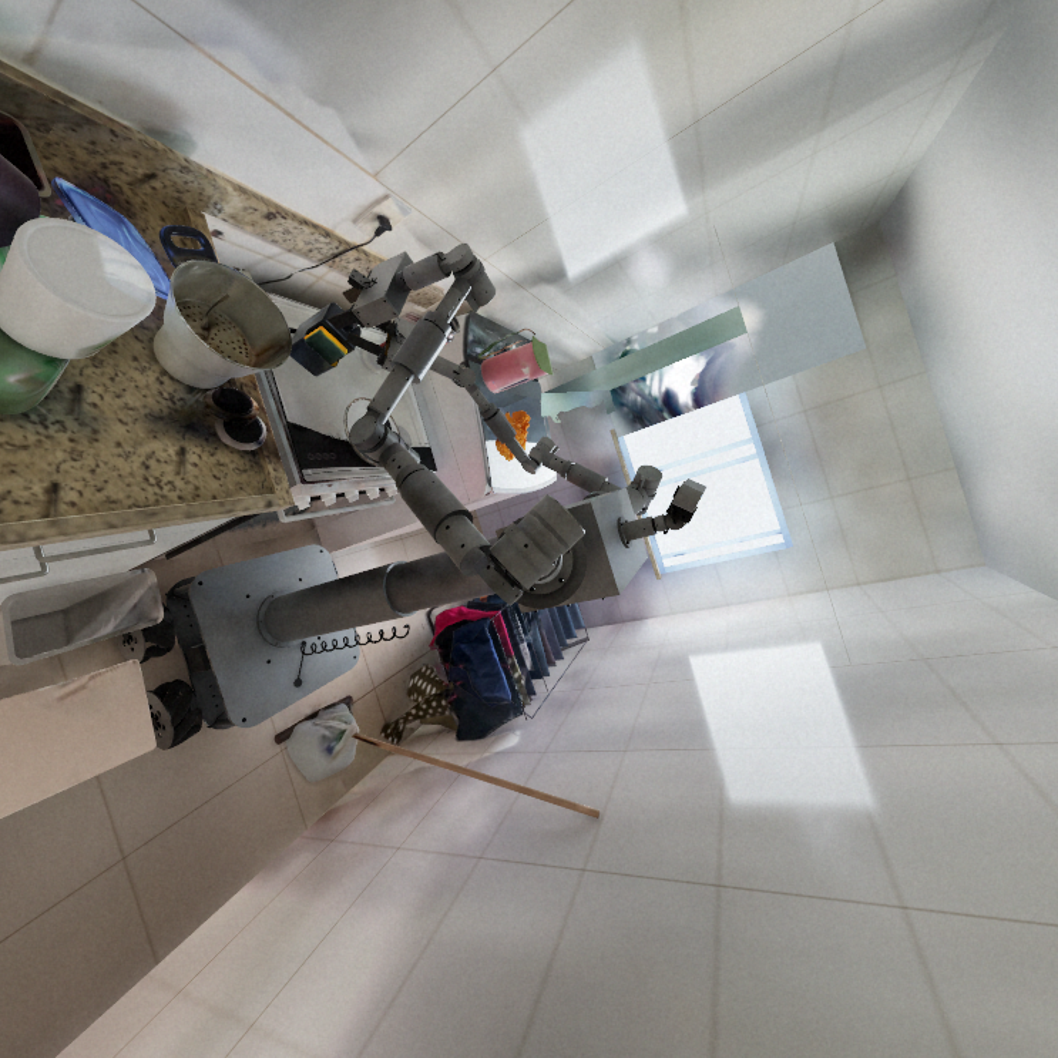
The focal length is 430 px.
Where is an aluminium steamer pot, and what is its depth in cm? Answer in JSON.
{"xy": [268, 349], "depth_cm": 79.8}
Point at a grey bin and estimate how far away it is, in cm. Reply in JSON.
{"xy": [40, 615], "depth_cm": 118.9}
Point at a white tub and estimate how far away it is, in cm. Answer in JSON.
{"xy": [50, 261], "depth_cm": 50.2}
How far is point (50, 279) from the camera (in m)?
0.497
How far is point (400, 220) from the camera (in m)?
1.069
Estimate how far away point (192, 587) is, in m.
1.257
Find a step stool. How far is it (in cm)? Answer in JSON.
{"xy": [4, 739], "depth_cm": 89.3}
